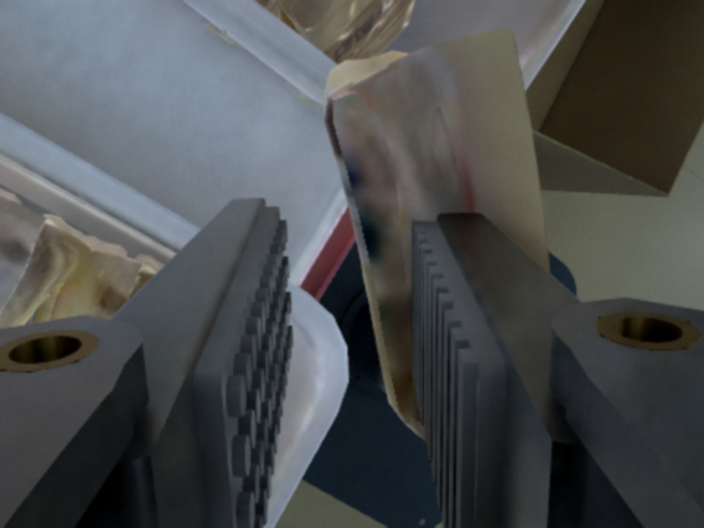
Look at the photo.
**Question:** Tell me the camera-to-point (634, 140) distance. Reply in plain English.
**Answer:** 1.220m.

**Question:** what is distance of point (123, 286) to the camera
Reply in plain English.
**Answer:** Close to 0.215m.

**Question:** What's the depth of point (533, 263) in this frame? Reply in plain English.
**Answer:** The camera is 0.073m from point (533, 263).

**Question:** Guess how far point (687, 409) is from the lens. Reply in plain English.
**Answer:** It's roughly 0.036m from the lens.

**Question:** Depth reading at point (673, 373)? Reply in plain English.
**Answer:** About 0.040m from the camera.

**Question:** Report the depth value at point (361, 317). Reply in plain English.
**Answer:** The camera is 1.142m from point (361, 317).

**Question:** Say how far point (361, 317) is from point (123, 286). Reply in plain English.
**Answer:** Around 0.934m.

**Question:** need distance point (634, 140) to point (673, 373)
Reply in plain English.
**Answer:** Roughly 1.277m in a straight line.

